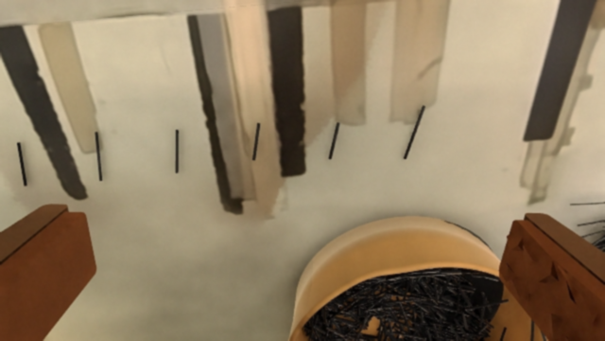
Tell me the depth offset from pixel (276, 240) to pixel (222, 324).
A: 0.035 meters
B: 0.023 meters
A

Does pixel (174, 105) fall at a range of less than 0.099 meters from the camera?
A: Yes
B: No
B

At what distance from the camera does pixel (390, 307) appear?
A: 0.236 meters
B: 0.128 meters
A

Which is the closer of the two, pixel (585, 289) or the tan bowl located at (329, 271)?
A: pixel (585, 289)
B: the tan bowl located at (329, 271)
A

